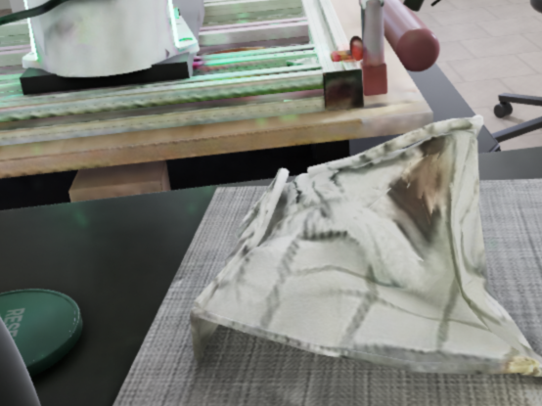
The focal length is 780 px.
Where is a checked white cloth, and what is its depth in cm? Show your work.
Pixel: (336, 281)
Opposite edges: (191, 334), (485, 250)
Size in pixels = sqrt((485 - 191)^2 + (334 - 250)^2) = 306 px
Actual size: about 15.8 cm
Distance = focal length * actual size / size in pixels = 780 * 15.8 / 306 = 40.3 cm
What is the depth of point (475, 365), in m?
0.32
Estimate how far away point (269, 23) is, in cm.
97.8
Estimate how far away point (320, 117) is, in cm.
77.8
